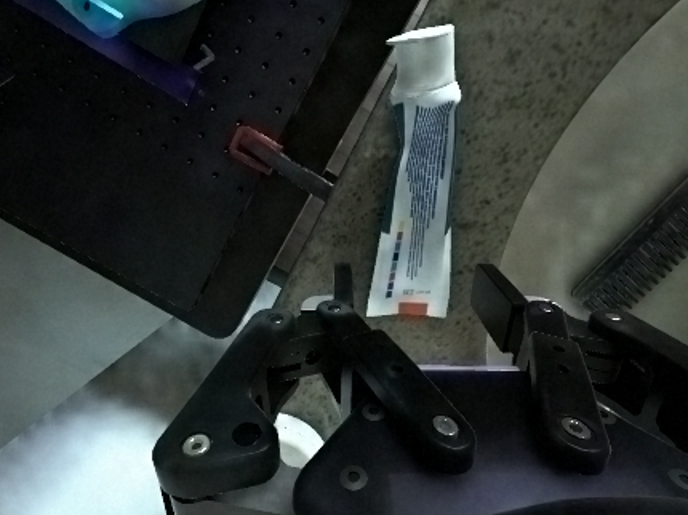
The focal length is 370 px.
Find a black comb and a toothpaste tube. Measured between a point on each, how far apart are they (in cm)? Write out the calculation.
Black comb: pixel (668, 208), depth ≈ 33.5 cm
Toothpaste tube: pixel (400, 261), depth ≈ 22.6 cm
Difference in the image plane ≈ 26.2 cm
Depth difference = 33.5 - 22.6 = 10.9 cm
Distance = √(difference in the image plane² + depth difference²) = √(26.2² + 10.9²) = 28.4 cm
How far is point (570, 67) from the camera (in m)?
0.202
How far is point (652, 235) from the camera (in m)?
0.342
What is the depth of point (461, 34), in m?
0.202
